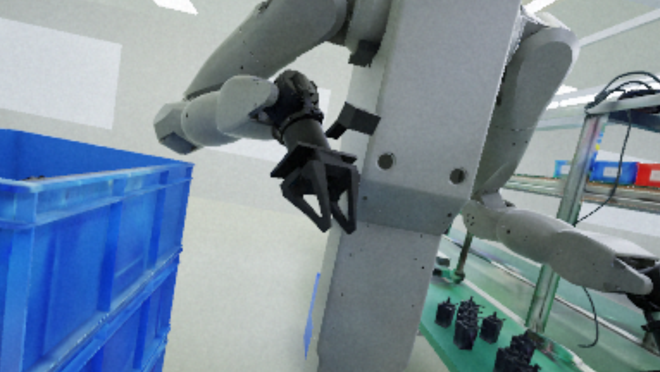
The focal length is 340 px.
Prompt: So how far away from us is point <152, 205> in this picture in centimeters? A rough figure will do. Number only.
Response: 51

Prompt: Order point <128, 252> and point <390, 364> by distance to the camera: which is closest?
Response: point <128, 252>

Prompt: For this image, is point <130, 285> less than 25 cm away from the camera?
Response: No.

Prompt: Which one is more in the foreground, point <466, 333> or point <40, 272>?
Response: point <40, 272>

